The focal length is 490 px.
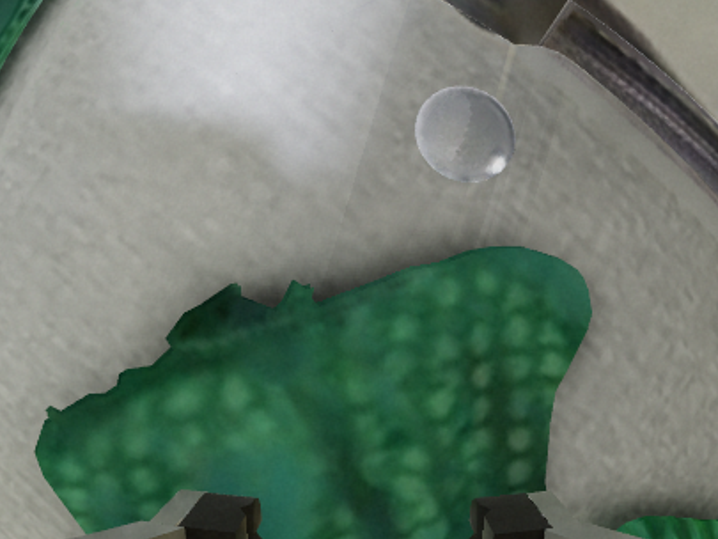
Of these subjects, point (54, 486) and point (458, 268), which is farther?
point (458, 268)

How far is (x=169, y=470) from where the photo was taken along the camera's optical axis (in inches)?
3.47

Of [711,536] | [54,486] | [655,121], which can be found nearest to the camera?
[54,486]

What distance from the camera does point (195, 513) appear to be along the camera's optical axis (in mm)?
69

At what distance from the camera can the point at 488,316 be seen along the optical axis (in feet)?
0.365

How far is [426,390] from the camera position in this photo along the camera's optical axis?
106 mm

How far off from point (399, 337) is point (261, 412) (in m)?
0.034

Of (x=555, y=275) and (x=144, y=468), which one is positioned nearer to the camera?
(x=144, y=468)

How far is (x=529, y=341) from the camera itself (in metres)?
0.113

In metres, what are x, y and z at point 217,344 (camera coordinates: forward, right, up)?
(0.094, -0.028, -0.015)

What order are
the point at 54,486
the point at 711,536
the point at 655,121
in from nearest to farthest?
the point at 54,486
the point at 711,536
the point at 655,121

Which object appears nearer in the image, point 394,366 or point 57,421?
point 57,421

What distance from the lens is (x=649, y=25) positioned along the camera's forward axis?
0.083 metres

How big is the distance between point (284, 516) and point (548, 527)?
57mm

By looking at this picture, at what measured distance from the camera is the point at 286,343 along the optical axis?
99 millimetres

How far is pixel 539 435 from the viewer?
11.2 centimetres

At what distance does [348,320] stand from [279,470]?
3.5cm

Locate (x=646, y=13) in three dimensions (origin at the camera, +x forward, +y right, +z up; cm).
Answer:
(8.1, 6.2, 5.5)

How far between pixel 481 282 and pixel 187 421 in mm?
72

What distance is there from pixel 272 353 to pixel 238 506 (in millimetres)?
33

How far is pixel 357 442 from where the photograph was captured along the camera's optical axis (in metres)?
0.100

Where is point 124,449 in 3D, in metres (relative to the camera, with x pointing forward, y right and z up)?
(0.085, -0.047, -0.036)

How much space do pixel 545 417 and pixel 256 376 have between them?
0.072 m
